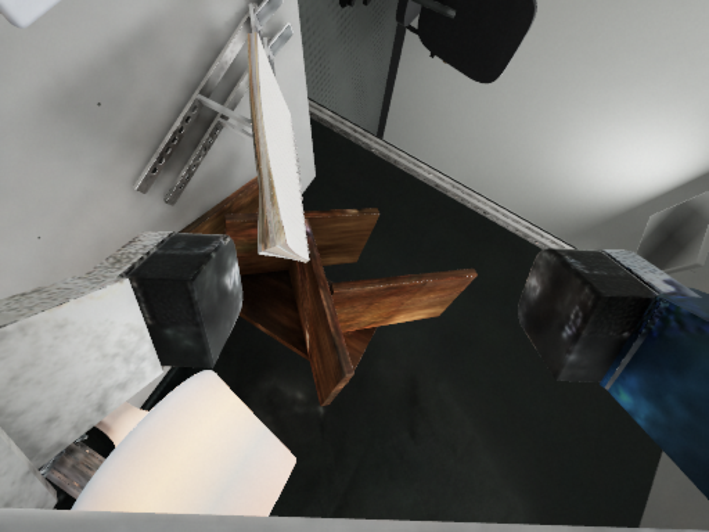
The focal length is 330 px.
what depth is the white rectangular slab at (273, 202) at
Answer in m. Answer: About 0.274 m.
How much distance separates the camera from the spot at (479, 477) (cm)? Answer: Looks like 76.5 cm.
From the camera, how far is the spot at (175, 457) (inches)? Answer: That's 11.9 in.
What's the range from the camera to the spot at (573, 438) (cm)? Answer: About 79.5 cm.
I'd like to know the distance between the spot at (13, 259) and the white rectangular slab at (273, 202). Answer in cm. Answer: It's about 21.5 cm.
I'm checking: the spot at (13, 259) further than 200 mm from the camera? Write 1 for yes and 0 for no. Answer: 1
